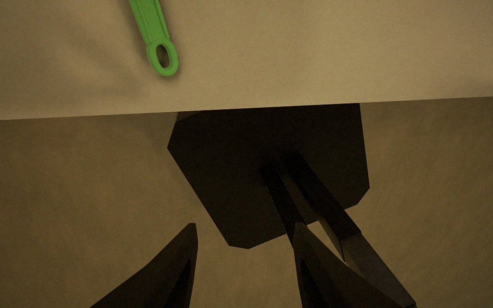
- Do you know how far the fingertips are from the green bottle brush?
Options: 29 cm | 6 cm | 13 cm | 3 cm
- 13 cm
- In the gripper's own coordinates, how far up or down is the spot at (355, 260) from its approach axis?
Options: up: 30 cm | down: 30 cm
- down: 30 cm
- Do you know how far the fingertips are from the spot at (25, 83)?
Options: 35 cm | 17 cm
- 17 cm
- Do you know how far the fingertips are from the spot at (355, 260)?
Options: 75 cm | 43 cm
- 43 cm
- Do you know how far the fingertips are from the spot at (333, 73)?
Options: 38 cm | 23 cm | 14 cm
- 14 cm
